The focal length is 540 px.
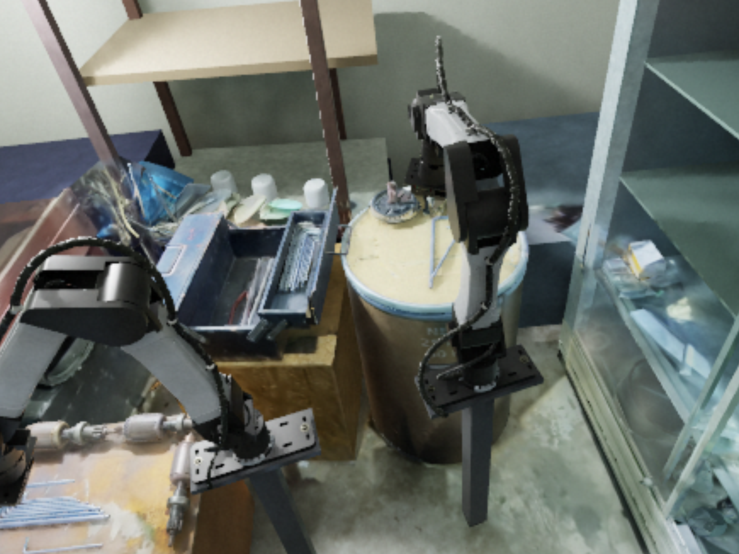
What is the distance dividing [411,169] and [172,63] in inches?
29.03

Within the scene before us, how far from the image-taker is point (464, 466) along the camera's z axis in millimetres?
1185

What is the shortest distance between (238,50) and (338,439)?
40.40 inches

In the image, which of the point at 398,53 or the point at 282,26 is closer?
the point at 282,26

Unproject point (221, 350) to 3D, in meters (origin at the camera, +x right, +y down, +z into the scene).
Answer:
(-0.326, 0.161, 1.223)

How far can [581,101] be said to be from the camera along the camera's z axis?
200.1 cm

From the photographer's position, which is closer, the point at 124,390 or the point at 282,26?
the point at 282,26

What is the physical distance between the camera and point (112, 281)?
63.9 centimetres

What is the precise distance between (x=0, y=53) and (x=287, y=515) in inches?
71.32

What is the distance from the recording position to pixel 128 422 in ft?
3.619

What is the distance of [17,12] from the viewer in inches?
68.62

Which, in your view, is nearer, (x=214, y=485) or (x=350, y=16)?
(x=214, y=485)

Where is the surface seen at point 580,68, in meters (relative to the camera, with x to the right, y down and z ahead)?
(0.766, -0.757, 1.914)

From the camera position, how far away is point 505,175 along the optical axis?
66.4cm

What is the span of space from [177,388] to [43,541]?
0.517 metres

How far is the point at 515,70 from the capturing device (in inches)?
75.33

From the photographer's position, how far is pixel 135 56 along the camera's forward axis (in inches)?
55.22
